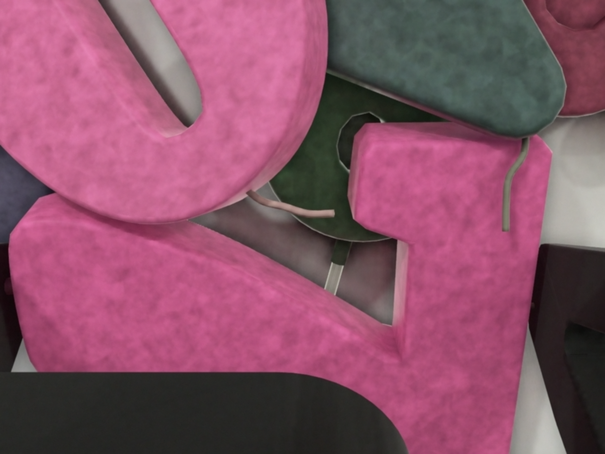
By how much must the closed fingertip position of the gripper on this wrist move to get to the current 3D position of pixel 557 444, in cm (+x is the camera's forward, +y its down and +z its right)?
(1.9, 3.1, 5.0)

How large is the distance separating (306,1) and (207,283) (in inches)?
1.60

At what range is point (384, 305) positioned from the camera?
12.3cm

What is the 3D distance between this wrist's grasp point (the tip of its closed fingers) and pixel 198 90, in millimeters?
33

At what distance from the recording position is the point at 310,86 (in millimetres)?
88

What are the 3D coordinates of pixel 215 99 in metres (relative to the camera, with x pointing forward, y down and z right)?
(0.087, -0.015, -0.011)

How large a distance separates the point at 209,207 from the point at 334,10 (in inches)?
1.19

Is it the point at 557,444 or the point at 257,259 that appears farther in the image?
the point at 557,444

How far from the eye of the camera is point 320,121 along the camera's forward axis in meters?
0.107

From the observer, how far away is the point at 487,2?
0.292 ft

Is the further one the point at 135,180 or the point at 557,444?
the point at 557,444

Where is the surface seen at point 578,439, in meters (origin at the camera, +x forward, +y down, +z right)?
(0.094, 0.028, 0.036)

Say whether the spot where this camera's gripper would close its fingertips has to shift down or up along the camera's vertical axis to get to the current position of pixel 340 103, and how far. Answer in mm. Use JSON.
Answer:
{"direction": "up", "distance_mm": 27}

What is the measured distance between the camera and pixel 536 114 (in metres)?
0.089

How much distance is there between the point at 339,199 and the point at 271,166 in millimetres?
22

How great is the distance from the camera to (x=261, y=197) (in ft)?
0.306

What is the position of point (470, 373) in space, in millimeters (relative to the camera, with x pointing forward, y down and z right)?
(109, 22, 25)

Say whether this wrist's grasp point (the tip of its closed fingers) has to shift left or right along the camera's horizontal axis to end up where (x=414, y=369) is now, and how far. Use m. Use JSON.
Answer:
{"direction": "right", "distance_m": 0.021}

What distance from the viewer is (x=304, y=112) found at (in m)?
0.089

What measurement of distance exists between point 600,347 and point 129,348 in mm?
66

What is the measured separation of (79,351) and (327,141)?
48 mm

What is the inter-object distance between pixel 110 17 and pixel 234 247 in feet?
0.135

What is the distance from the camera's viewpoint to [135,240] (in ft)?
0.322

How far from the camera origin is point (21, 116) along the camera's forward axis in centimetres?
9.6
